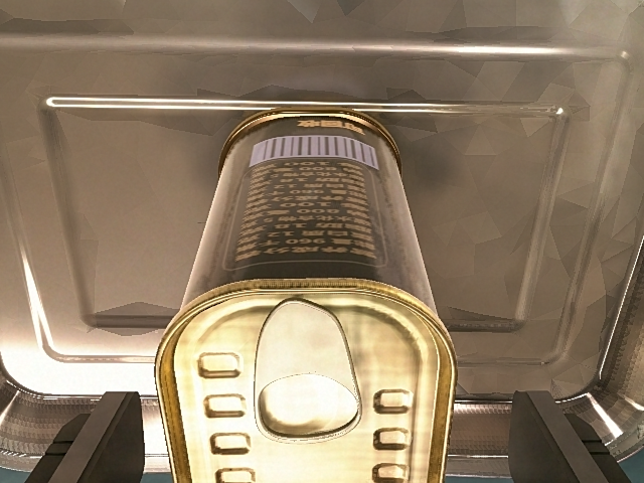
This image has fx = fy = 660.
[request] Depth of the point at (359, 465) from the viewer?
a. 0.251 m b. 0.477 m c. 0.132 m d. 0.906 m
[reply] c
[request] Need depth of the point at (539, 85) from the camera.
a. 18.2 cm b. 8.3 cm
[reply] a
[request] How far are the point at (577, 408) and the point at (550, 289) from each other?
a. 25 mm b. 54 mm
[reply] b
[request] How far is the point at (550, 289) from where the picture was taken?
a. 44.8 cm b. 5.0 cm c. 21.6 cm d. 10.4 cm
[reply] c
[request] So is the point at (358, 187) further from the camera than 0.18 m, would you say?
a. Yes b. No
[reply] b
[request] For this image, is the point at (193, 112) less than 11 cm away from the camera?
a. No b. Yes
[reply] a
